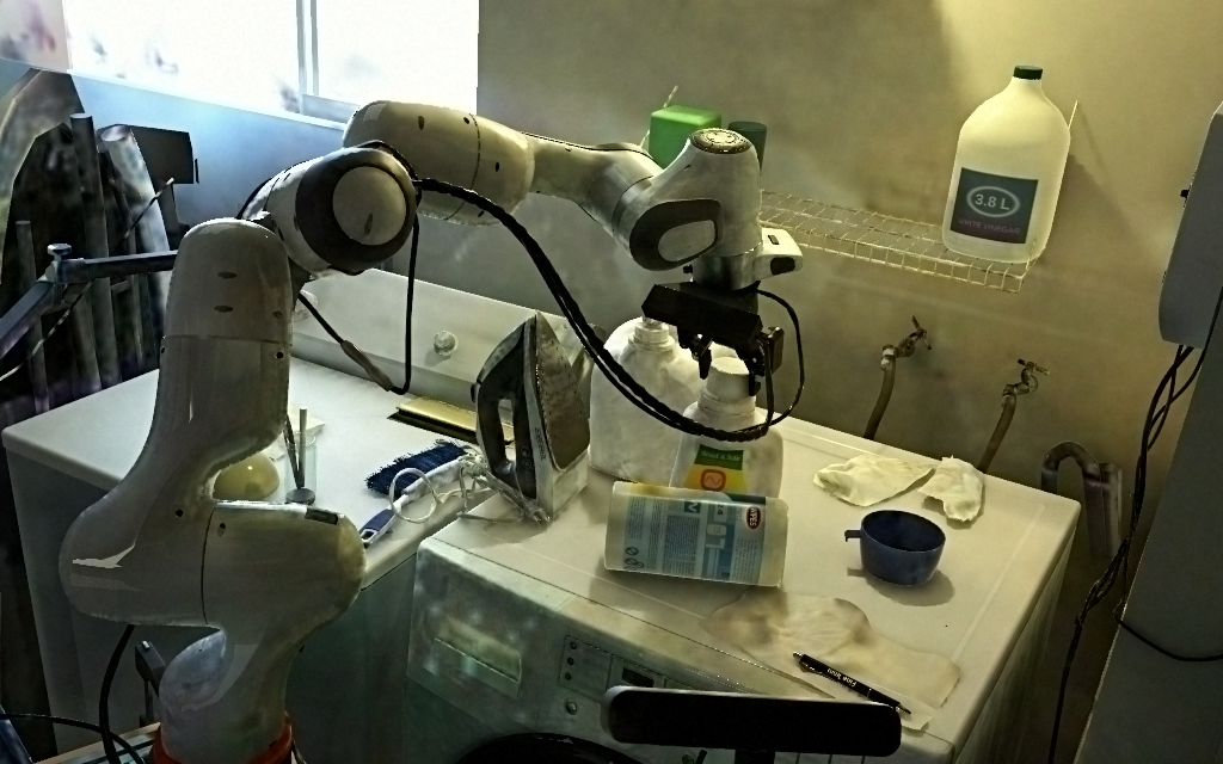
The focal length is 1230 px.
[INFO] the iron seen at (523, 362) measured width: 0.5 feet
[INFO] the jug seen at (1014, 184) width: 0.5 feet
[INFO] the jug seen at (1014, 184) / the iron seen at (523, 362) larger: The jug
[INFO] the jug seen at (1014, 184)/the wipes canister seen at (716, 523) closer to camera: The wipes canister
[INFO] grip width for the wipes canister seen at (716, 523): 0.3 feet
